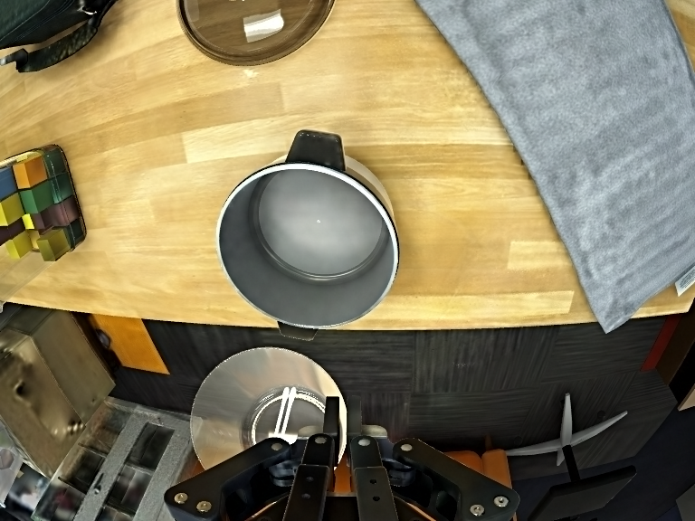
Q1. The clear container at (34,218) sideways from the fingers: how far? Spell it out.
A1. left by twenty-nine centimetres

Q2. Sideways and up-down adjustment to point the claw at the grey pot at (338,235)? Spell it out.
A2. left by zero centimetres, up by nine centimetres

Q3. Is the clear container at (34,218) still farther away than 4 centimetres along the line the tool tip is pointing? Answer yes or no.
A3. yes

